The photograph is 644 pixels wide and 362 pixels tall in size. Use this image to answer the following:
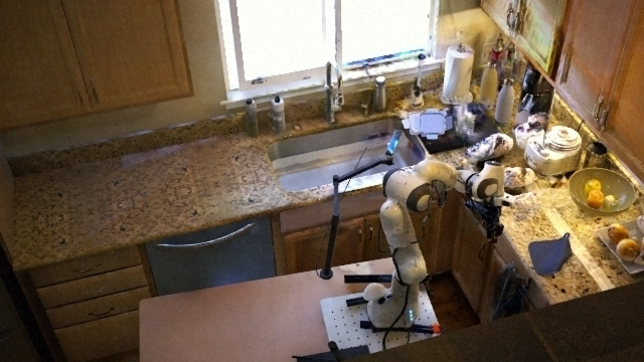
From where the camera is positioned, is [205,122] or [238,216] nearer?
[238,216]

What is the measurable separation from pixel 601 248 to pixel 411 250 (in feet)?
3.04

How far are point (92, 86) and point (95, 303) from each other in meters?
1.08

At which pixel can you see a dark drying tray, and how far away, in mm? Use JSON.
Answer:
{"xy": [477, 129], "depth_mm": 3864}

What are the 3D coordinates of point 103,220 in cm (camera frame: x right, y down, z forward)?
(-101.1, 18.4, 346.4)

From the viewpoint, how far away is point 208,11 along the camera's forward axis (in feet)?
11.34

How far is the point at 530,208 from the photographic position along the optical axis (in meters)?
3.45

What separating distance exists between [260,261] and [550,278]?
4.588ft

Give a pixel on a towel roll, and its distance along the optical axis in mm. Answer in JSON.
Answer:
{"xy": [459, 63], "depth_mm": 3875}

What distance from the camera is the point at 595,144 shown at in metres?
3.58

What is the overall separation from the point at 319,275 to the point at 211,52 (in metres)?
1.18

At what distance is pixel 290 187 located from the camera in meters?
3.95

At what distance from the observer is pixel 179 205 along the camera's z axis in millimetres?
3526

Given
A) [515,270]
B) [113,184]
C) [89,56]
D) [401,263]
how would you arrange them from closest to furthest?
[401,263] → [89,56] → [515,270] → [113,184]

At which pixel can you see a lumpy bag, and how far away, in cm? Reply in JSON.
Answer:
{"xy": [496, 144], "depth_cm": 364.7}

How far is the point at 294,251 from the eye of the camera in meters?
3.76

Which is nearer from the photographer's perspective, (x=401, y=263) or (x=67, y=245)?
(x=401, y=263)

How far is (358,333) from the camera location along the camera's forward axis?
3.16 metres

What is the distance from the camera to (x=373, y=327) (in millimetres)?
3140

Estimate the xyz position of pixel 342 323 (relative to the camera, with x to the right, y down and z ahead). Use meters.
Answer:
(0.088, 0.608, 3.203)

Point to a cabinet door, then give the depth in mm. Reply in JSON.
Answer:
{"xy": [603, 20], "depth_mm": 2869}
